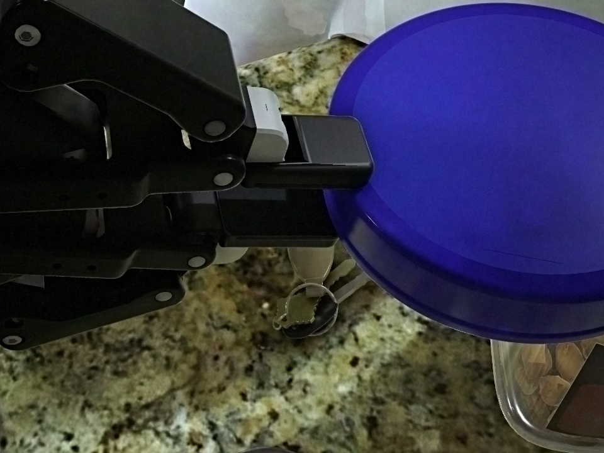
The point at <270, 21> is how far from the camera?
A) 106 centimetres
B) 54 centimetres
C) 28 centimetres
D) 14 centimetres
B)
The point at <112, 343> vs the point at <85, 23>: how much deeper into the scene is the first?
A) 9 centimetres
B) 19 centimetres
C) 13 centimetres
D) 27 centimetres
D)
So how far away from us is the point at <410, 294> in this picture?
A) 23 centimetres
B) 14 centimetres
A)
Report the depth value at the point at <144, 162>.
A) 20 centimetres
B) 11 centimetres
A)
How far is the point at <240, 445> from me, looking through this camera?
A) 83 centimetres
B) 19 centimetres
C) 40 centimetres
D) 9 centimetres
C)
